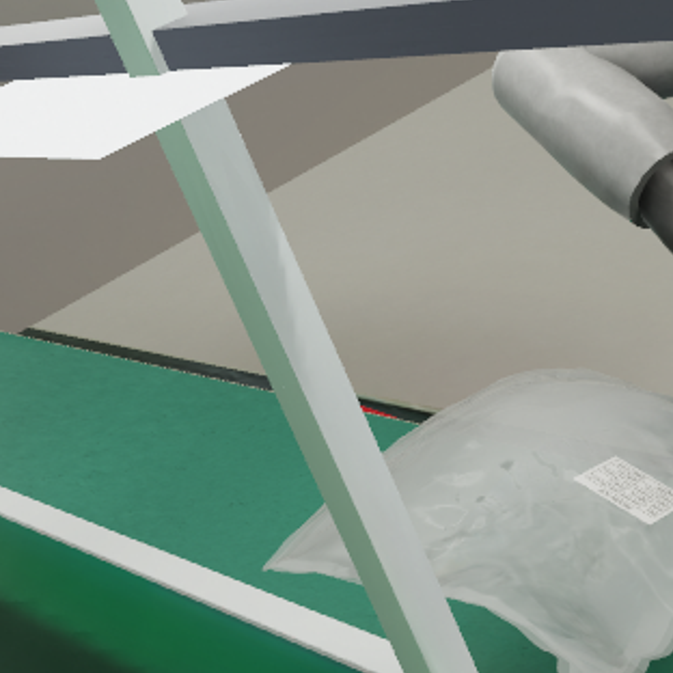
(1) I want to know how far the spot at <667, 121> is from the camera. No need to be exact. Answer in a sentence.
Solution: The depth is 98 centimeters.
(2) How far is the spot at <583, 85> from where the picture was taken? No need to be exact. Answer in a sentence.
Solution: That's 101 centimeters.
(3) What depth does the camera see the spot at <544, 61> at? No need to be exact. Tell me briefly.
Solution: Roughly 104 centimeters from the viewpoint.
